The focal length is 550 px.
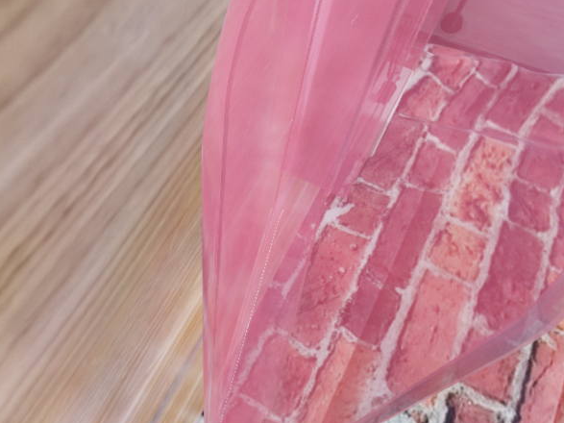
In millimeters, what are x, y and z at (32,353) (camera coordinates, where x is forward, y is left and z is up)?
(109, 54, -30)

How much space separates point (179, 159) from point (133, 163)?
0.100ft

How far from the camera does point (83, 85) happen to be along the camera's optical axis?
0.09 meters

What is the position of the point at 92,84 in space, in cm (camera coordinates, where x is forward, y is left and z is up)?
(9.0, 3.3, 2.2)

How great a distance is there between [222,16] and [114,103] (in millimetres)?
49

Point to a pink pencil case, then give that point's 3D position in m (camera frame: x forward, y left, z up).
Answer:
(379, 167), at (0.027, -0.004, 0.002)

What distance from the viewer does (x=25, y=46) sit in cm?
6.9

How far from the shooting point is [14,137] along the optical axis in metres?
0.07

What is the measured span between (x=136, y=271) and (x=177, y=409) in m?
0.25

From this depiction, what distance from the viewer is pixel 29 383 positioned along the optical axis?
11.3cm

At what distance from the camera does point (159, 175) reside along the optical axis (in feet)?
0.46

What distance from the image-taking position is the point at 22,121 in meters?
0.07

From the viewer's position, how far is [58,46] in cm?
7.6

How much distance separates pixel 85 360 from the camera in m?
0.14
